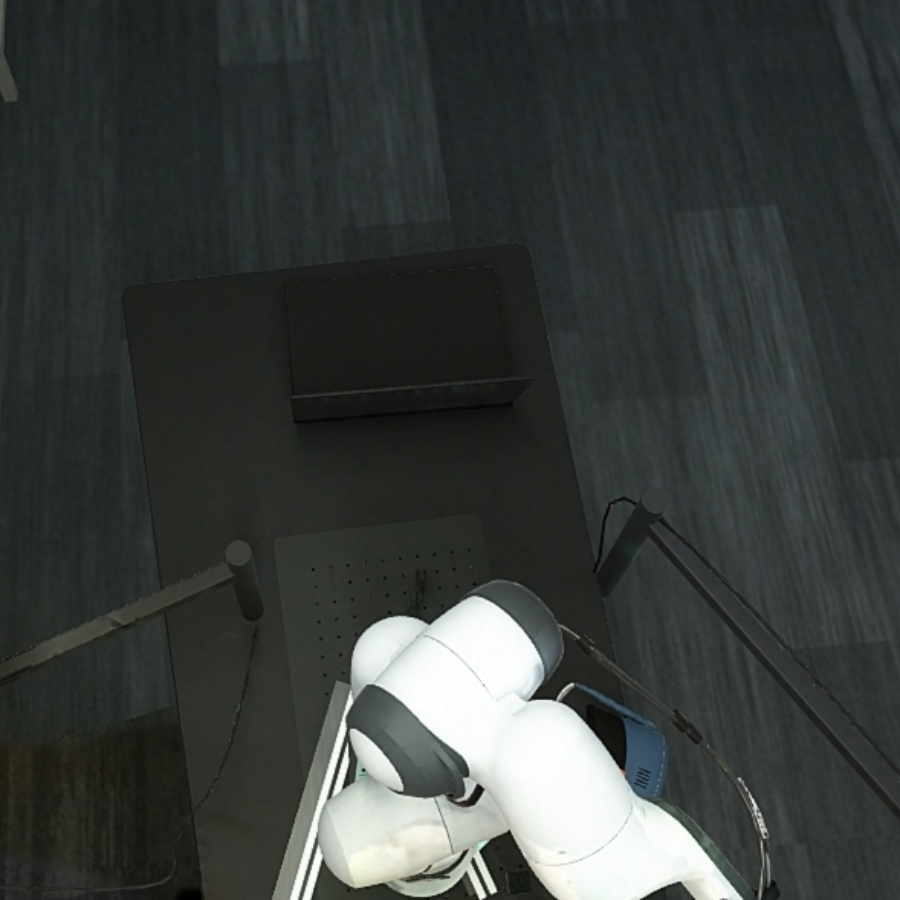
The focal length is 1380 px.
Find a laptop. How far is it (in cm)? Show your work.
Location: (369, 326)
Edge pixels: (289, 353), (503, 335)
Size in pixels = √((503 − 289)² + (353 − 335)²) = 215 px
Real size ≈ 33.8 cm
Depth = focal length × real size / size in pixels = 1380 × 33.8 / 215 = 216.9 cm
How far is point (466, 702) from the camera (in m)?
1.177
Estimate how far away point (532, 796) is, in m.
1.137
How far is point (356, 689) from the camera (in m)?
1.307
